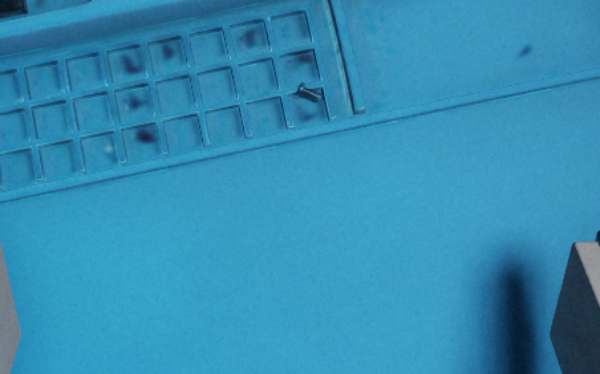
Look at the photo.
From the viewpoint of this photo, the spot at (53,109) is 16 centimeters away.
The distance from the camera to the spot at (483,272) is 16 centimeters.
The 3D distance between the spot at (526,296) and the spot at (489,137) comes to 3 centimeters.
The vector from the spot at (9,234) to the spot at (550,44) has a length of 10 centimeters.
